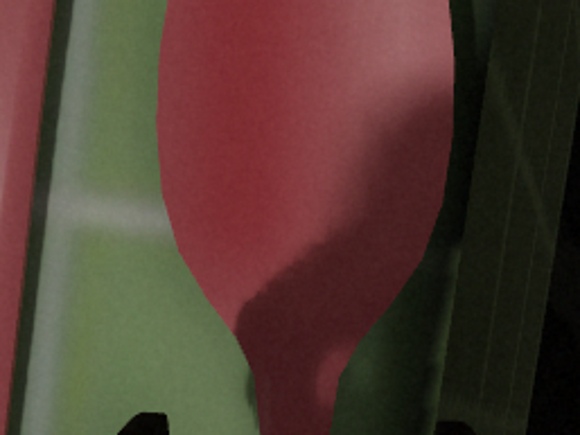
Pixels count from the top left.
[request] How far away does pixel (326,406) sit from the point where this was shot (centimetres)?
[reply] ~12.7 centimetres.
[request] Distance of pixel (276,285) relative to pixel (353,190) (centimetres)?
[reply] ~1.4 centimetres.
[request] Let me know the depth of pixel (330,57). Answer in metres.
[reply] ~0.120 metres.
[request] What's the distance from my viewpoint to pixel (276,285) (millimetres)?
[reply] ~124 millimetres.
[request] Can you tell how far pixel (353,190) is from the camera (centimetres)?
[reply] ~12.2 centimetres.
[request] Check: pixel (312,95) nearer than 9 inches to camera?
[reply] Yes.
